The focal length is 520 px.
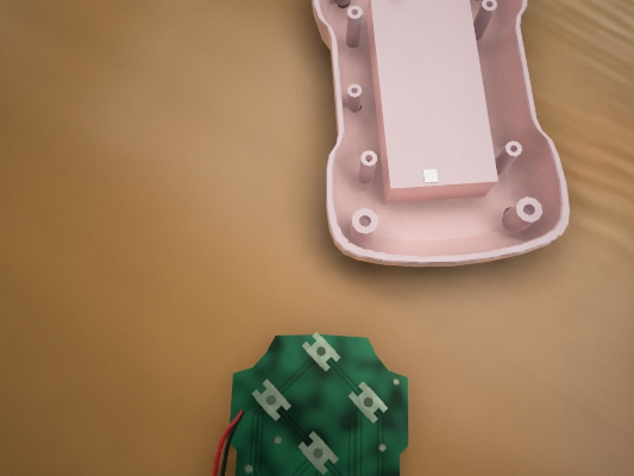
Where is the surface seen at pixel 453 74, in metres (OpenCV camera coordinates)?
(0.033, -0.039, 0.123)

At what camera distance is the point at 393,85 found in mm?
122

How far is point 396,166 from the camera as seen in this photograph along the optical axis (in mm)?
118

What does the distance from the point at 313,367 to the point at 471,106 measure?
7.0cm

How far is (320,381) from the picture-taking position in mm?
118

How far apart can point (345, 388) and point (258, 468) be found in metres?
0.025

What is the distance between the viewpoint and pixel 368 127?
0.433 ft

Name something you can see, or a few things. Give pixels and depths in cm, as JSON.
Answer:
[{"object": "pale pink bottom housing", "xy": [458, 123], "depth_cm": 12.0}, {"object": "green circuit board", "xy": [344, 431], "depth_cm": 11.5}]

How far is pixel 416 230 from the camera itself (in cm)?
12.5

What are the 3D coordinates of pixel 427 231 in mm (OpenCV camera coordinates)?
(27, -2, 125)

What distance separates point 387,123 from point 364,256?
0.032 meters

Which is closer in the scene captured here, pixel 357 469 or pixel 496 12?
pixel 357 469

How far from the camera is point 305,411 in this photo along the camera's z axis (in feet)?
0.381

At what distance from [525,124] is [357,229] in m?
0.048

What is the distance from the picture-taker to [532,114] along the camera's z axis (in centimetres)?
11.8

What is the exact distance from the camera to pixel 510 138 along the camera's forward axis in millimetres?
128

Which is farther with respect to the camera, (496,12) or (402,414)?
(496,12)
